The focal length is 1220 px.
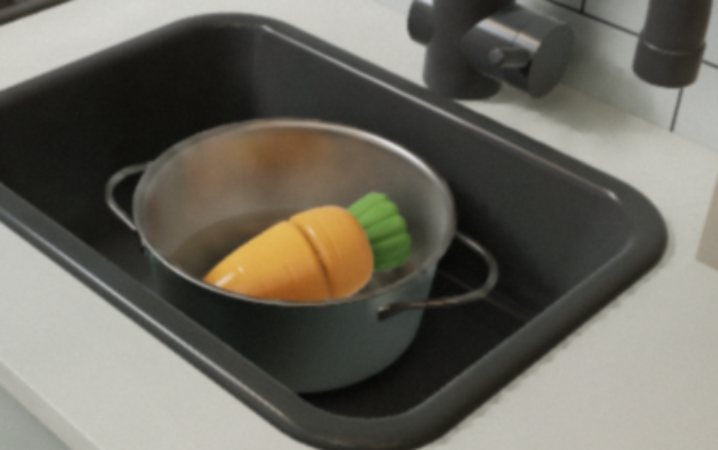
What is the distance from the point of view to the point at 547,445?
1.159 feet

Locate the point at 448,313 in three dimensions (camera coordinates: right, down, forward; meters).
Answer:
(0.035, 0.035, 0.491)

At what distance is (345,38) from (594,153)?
13.1cm

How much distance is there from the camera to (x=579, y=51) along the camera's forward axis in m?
0.512

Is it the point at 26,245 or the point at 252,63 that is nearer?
the point at 26,245

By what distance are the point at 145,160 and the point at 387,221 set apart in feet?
0.418

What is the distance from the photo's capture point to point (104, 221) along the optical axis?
20.50 inches

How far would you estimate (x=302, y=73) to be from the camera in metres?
0.536

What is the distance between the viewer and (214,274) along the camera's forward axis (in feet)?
1.493

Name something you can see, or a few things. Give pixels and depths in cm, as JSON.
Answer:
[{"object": "tap lever", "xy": [528, 55], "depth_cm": 47.4}]

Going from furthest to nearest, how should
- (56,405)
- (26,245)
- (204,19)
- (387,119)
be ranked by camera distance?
(204,19), (387,119), (26,245), (56,405)

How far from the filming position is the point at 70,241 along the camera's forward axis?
0.406 m

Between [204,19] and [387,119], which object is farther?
[204,19]

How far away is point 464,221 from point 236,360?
0.527 ft

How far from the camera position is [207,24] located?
1.788ft

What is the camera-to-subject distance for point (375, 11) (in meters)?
0.572

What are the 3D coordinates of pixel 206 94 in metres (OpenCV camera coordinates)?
(-0.070, -0.060, 0.555)

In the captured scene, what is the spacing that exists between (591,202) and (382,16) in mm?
160
